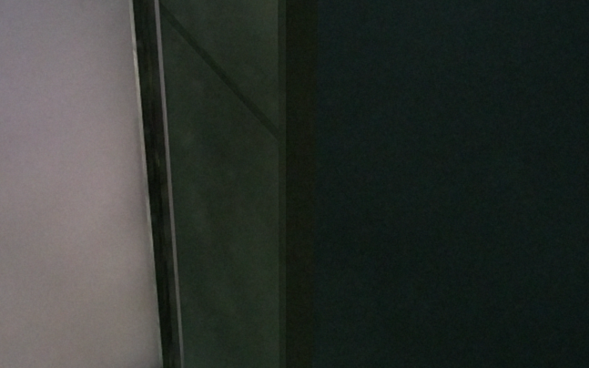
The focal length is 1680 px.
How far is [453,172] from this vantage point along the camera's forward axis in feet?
12.94

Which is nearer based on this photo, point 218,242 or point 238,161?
point 238,161

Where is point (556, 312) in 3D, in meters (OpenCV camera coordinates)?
(0.558, 0.274, 3.592)

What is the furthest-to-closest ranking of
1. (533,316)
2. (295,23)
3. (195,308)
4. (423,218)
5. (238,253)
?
1. (423,218)
2. (533,316)
3. (195,308)
4. (238,253)
5. (295,23)

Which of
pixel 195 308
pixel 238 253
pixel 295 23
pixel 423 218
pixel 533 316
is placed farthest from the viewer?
pixel 423 218

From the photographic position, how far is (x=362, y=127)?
13.358ft

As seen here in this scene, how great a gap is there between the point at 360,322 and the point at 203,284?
921 millimetres

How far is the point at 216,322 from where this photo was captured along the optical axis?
8.881 feet

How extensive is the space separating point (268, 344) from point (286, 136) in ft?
1.50

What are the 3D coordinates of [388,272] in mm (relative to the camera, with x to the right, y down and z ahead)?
(205, 194, 3684)

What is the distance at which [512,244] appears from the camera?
3755 millimetres

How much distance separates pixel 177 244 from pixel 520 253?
1205mm

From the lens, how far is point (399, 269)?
3693 mm

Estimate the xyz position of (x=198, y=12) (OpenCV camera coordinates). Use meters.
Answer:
(-0.132, -0.238, 2.332)

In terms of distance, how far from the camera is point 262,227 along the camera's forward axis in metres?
2.39

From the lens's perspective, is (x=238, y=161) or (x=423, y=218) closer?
(x=238, y=161)

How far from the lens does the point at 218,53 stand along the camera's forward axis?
2.32 metres

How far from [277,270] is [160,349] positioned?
201 millimetres

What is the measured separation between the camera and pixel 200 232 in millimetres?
2629

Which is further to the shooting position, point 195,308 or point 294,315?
point 195,308

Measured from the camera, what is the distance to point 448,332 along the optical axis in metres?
3.54

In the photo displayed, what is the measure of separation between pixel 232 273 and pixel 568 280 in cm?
130.5

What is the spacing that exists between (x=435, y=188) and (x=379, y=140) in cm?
21.3
